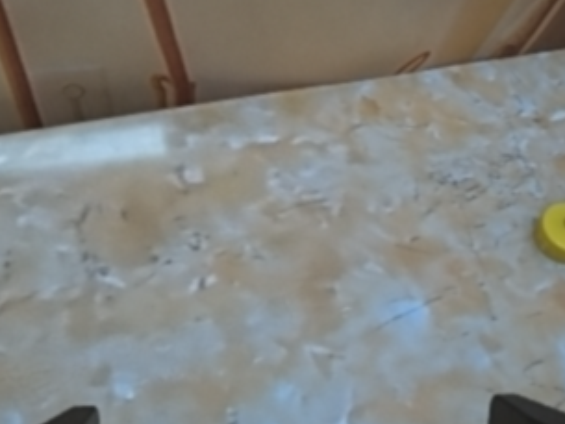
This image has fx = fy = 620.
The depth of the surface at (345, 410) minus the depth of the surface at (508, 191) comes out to -9.5 cm.
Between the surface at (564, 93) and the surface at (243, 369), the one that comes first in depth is the surface at (243, 369).
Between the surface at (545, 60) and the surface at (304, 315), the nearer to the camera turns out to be the surface at (304, 315).
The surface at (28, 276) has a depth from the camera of 34.6 cm.
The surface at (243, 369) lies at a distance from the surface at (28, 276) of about 13.0 cm.
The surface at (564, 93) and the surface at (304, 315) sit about 27.9 cm from each other.
